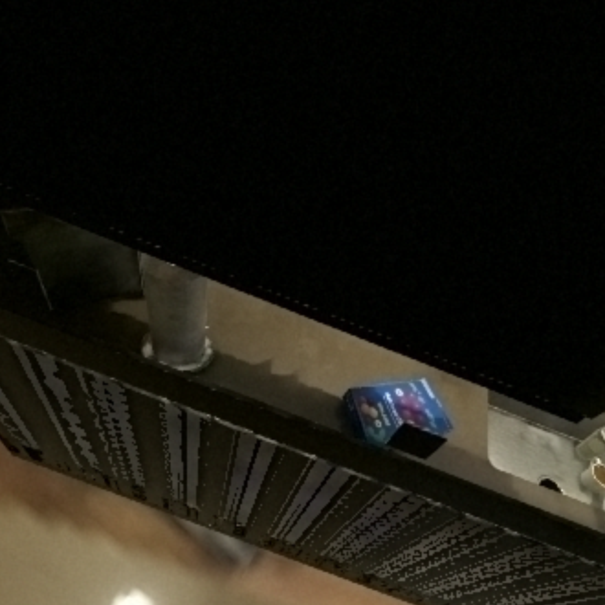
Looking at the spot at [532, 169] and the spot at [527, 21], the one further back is the spot at [532, 169].
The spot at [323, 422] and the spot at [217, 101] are 0.751 m apart.
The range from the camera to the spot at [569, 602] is 1.115 m.
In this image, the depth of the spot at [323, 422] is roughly 1.007 m.
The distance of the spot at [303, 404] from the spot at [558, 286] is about 0.682 m.
